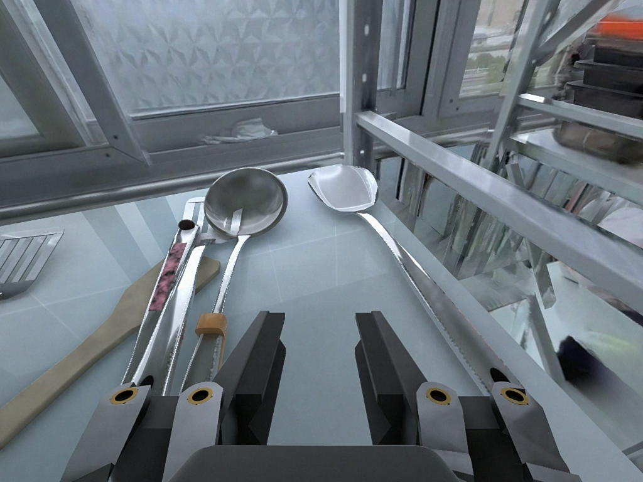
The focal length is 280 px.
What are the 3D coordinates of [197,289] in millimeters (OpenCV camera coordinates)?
(-124, 48, 281)

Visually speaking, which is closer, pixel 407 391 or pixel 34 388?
pixel 407 391

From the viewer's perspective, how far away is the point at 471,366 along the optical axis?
0.631 feet

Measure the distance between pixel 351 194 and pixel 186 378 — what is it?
0.978 feet

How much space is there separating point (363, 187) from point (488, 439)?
1.200 feet

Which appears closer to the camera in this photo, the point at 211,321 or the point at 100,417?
the point at 100,417

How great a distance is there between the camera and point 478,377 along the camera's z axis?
0.614ft

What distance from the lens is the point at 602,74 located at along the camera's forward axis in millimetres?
497

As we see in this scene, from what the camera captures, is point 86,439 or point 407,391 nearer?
point 86,439

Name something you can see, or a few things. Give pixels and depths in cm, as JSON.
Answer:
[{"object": "light wooden spatula", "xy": [30, 407], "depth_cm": 19.9}, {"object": "steel slotted turner", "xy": [11, 289], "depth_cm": 29.3}, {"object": "steel ladle", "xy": [262, 192], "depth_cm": 38.8}, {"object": "steel wok spatula", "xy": [345, 184], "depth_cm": 41.8}]

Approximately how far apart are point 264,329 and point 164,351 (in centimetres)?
11.3

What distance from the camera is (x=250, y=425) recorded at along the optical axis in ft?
0.28

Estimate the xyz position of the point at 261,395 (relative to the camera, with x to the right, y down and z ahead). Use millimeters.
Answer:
(-17, 45, 81)

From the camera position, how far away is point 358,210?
14.51 inches

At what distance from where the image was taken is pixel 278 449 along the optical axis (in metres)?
0.02

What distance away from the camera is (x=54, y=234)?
340 millimetres

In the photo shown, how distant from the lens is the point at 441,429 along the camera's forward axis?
63mm

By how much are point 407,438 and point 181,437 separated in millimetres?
58
